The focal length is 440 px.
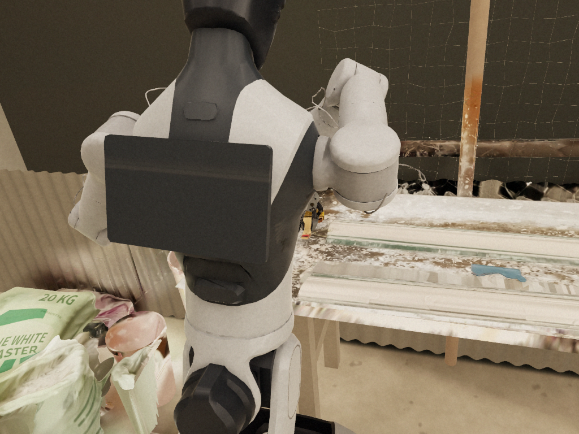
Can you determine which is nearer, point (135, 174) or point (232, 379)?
point (135, 174)

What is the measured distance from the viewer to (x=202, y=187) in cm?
65.1

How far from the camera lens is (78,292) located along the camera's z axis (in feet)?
6.28

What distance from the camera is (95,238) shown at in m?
1.06

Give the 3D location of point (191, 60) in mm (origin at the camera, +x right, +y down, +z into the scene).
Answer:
(-157, -251, 712)

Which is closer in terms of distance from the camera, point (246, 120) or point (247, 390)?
point (246, 120)

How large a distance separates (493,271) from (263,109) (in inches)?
30.39

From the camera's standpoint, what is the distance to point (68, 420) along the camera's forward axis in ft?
4.47

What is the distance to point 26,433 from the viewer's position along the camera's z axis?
1.40 m

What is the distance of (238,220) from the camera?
64.4cm

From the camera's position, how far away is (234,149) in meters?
0.62

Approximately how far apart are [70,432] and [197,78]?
4.082 feet

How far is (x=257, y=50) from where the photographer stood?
2.409ft

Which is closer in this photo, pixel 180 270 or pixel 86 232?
pixel 86 232

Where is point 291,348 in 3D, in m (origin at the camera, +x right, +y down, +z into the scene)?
(0.004, 0.276, 0.929)

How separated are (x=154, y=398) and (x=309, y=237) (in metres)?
0.94

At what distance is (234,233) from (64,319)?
1.47 meters
